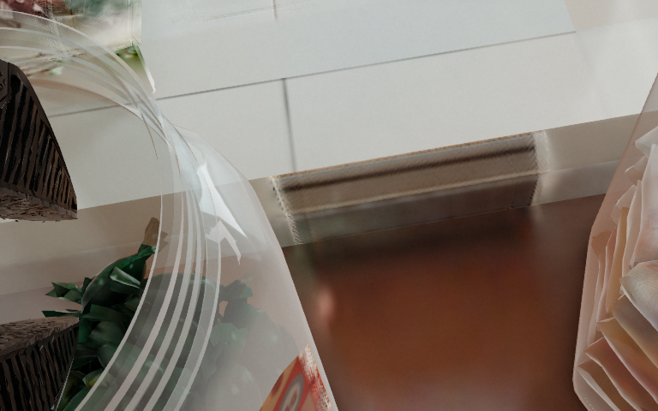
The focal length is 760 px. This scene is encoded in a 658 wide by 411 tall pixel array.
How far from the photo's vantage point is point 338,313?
12.86 inches

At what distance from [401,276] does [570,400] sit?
85 millimetres

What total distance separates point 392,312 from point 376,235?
0.037 m

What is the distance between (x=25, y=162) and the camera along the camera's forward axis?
0.509 feet

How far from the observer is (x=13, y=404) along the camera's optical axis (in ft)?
0.478

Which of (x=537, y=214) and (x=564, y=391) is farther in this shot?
(x=537, y=214)

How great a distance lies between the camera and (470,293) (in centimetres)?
32.5

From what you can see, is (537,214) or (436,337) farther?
(537,214)

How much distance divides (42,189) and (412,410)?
0.618 feet

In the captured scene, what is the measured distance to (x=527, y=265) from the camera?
1.079 ft

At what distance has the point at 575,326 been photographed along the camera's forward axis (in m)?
0.313

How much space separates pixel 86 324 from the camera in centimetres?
25.4

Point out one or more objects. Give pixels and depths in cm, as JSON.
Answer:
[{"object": "green candy", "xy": [132, 286], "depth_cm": 23.9}]

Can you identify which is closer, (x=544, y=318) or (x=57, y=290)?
(x=57, y=290)

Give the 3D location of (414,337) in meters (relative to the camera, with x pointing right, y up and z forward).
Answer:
(0.036, -0.055, 0.318)

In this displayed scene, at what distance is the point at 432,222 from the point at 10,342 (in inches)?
8.78

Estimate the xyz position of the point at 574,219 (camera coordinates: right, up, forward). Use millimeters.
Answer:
(109, -6, 337)

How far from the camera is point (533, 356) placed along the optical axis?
30.9cm
